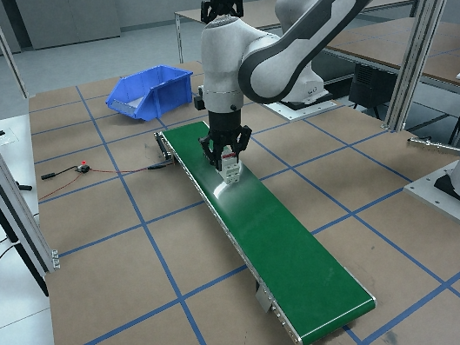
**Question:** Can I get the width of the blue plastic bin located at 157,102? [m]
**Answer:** 0.357 metres

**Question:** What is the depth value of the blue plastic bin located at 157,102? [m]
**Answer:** 1.273 metres

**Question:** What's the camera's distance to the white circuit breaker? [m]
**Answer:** 0.776 metres

